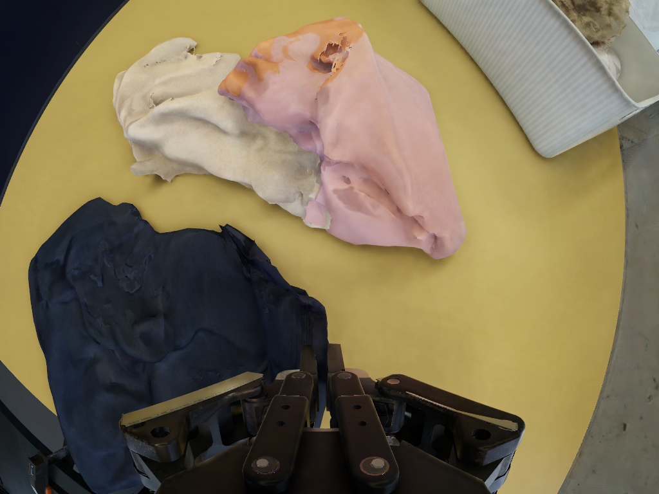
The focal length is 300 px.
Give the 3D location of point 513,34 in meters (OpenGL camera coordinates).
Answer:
(0.206, 0.238, -0.237)

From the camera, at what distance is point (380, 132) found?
0.174 metres

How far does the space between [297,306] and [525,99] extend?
343mm

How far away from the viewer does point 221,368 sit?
0.242 meters

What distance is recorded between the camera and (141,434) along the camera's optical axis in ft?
0.210

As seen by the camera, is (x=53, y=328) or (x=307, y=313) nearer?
(x=307, y=313)

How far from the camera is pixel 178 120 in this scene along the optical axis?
0.243 meters

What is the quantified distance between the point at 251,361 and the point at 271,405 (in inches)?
6.64

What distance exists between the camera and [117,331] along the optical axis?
234mm

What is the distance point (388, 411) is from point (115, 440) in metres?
0.314

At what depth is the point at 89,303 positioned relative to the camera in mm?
237

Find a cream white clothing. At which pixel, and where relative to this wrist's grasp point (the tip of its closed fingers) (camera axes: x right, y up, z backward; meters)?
[175,128], offset (-0.142, 0.175, -0.087)

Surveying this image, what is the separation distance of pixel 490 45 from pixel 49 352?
0.642 metres

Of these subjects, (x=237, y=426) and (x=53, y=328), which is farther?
(x=53, y=328)

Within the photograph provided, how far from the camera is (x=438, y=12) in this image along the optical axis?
12.77 inches

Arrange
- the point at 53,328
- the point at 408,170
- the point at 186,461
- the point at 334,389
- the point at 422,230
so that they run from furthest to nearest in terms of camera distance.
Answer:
the point at 53,328 → the point at 422,230 → the point at 408,170 → the point at 334,389 → the point at 186,461

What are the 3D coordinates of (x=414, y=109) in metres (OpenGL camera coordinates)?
(0.072, 0.115, -0.231)

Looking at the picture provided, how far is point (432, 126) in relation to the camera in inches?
9.62
